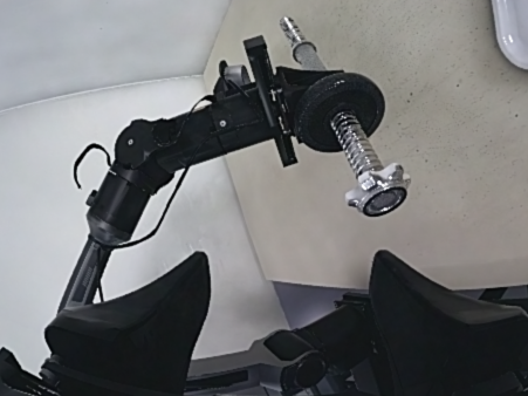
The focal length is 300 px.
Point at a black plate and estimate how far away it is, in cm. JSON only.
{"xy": [308, 111], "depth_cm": 26.2}
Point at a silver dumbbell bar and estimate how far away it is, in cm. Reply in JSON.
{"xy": [367, 155], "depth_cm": 23.2}
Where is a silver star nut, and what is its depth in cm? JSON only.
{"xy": [355, 198], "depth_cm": 21.5}
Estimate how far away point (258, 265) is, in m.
0.86
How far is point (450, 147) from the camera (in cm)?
29.0
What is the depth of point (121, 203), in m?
0.26
